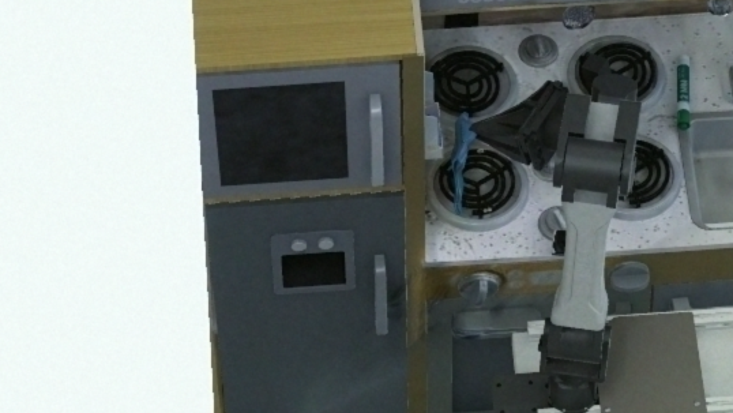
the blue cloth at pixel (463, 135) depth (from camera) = 449 cm.
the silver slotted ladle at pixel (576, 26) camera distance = 469 cm.
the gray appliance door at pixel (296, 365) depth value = 473 cm.
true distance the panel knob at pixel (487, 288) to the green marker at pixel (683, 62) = 43 cm.
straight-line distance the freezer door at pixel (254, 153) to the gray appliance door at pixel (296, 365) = 51 cm.
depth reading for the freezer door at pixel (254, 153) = 431 cm.
